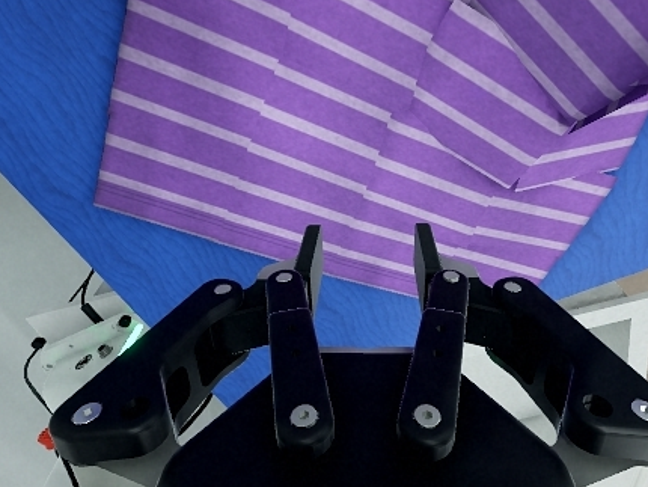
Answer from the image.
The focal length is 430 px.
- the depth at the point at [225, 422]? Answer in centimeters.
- 10.2 cm
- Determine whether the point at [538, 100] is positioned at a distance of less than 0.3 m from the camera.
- yes
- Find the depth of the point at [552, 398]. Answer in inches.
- 4.7 in
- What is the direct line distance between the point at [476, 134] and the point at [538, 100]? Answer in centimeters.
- 4.0 cm
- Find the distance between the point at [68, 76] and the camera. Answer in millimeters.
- 255 mm
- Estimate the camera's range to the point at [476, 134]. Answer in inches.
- 9.8 in
